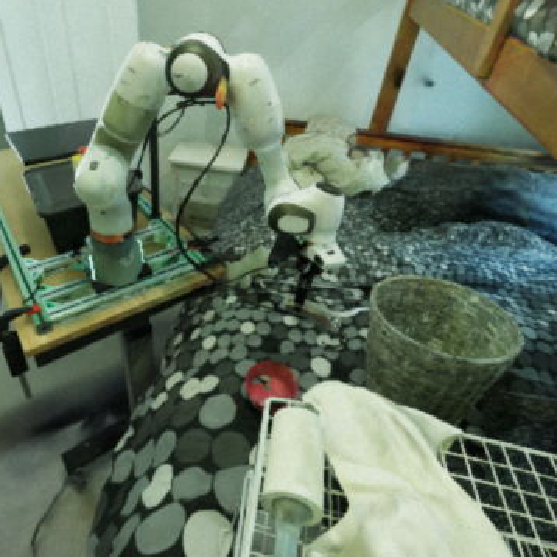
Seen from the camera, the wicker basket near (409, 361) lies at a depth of 0.8 m.
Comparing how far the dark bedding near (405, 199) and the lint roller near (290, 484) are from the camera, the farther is the dark bedding.
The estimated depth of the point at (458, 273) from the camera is 1.4 m.
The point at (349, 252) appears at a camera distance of 1.4 m.
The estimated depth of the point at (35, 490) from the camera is 1.4 m.
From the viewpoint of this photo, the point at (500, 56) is 0.8 m away.
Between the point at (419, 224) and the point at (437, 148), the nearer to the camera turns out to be the point at (419, 224).
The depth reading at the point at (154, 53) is 0.7 m.
